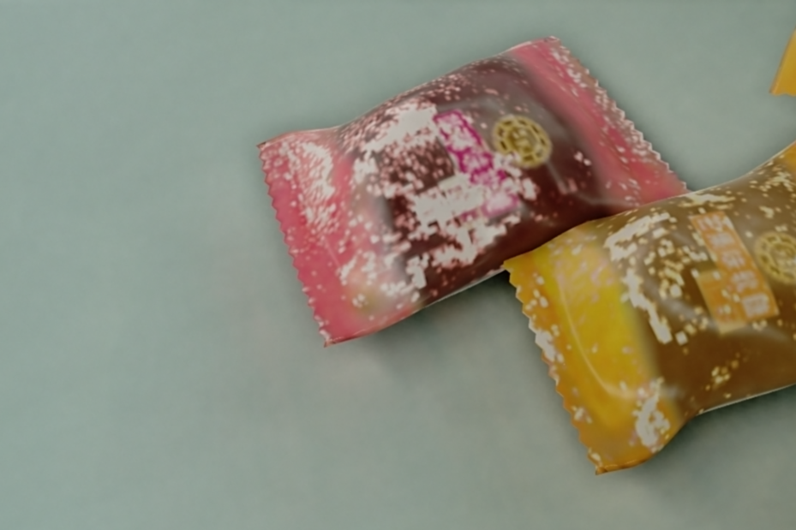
dist the orange candy packet at pixel column 670, row 288 to the pink candy packet at pixel column 493, row 199: 1.6 inches
the pink candy packet at pixel column 493, row 199 estimated length: 2.8 inches
the orange candy packet at pixel column 670, row 288 distance from lens: 11.9 inches
the pink candy packet at pixel column 493, row 199 depth value: 12.8 inches
